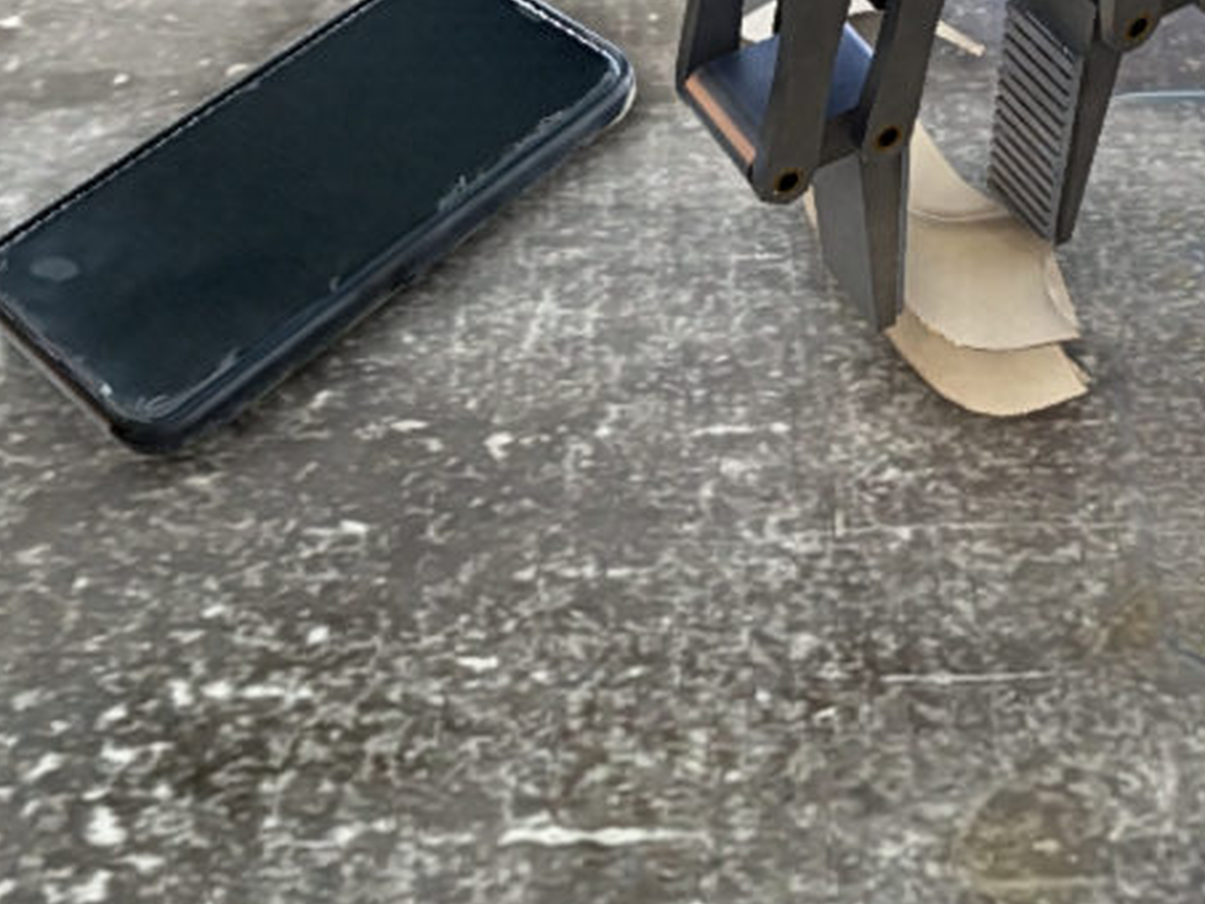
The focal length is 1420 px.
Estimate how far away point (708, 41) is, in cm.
25.0
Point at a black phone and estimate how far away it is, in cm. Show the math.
Location: (450, 120)
Edges: (51, 377), (539, 1)
Span in the image = √((539 - 51)² + (377 - 1)²) = 616 px
Physical span ≈ 15.4 cm
Depth = focal length × physical span / span in the image = 1420 × 15.4 / 616 = 35.5 cm
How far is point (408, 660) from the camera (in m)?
0.284
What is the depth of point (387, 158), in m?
0.348
